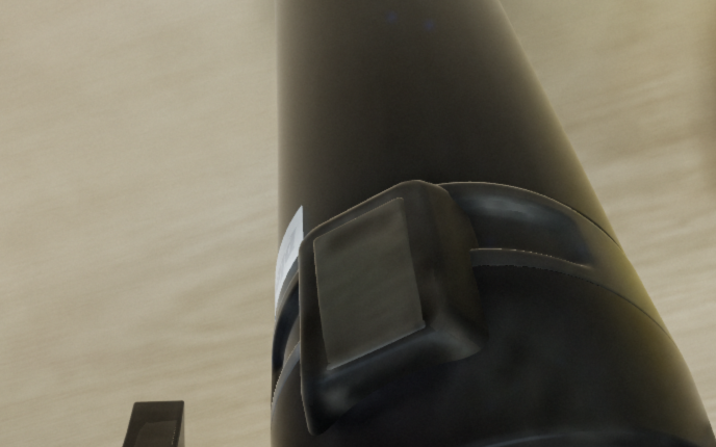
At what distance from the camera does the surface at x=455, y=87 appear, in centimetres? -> Maybe 18.5 cm.
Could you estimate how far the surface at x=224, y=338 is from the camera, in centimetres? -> 39.8 cm or so.
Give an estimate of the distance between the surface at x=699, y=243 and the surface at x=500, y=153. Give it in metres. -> approx 0.245 m
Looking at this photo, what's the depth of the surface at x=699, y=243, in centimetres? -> Close to 38.6 cm.
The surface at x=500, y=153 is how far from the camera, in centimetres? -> Depth: 16.6 cm.
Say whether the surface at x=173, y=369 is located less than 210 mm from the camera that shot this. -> no
